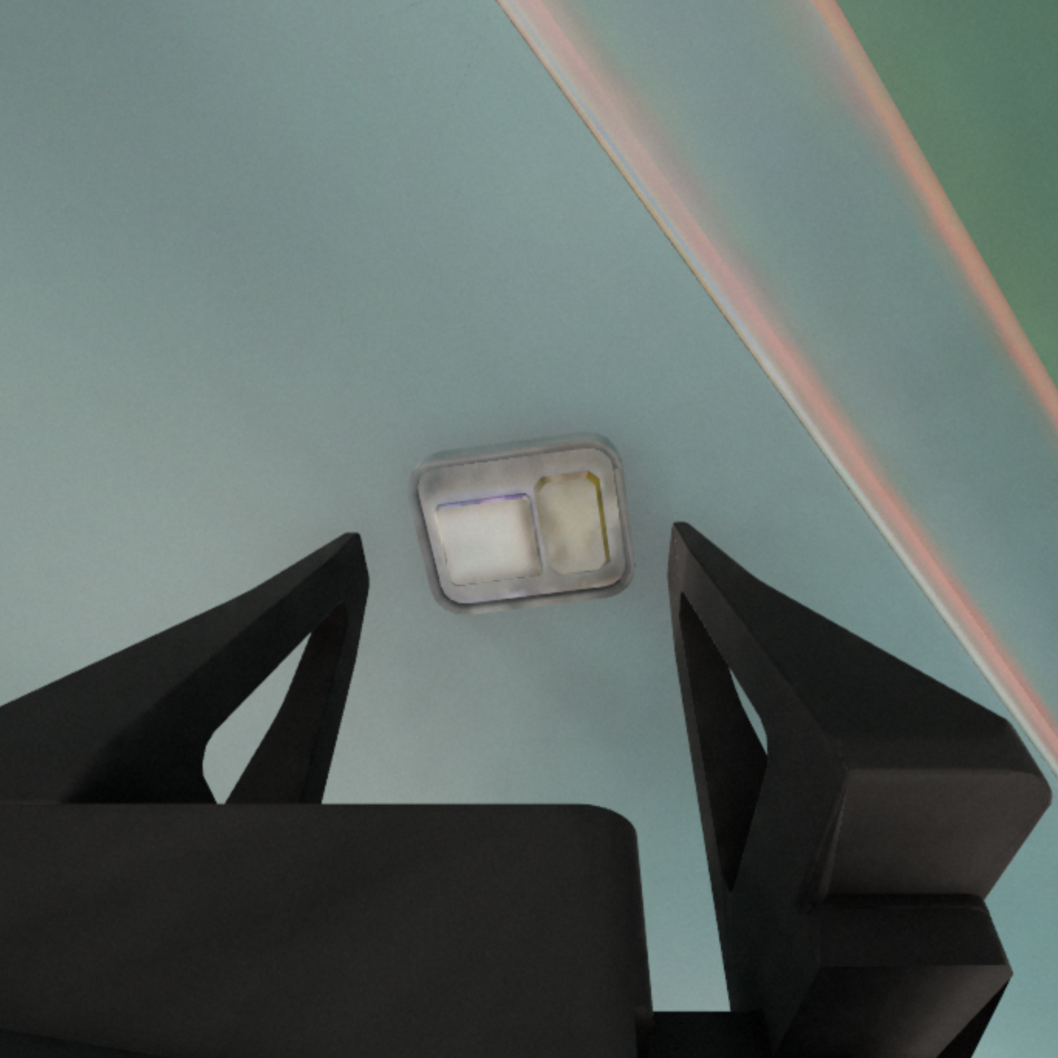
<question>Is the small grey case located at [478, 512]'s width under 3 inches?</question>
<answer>yes</answer>
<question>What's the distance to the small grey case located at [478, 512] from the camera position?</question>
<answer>13.9 centimeters</answer>
